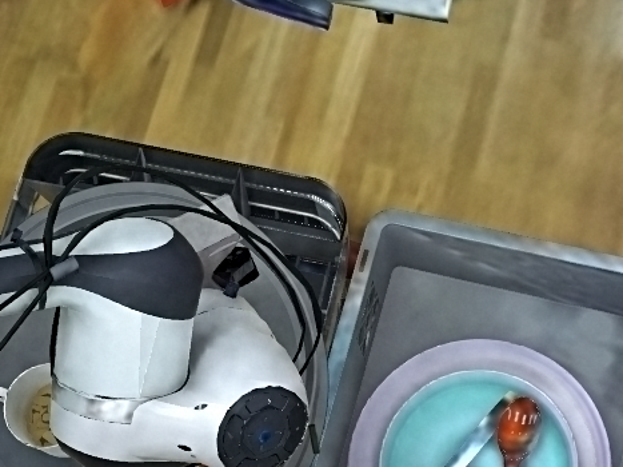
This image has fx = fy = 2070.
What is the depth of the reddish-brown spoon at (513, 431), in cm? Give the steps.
Real size ≈ 4.0 cm
Endpoints: (497, 431), (540, 431)
Size in pixels = 540 - 497 = 43 px
Depth = focal length · real size / size in pixels = 2070 · 4.0 / 43 = 192.6 cm
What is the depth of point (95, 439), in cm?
145.7
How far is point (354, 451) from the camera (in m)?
1.931
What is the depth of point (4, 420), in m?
1.833
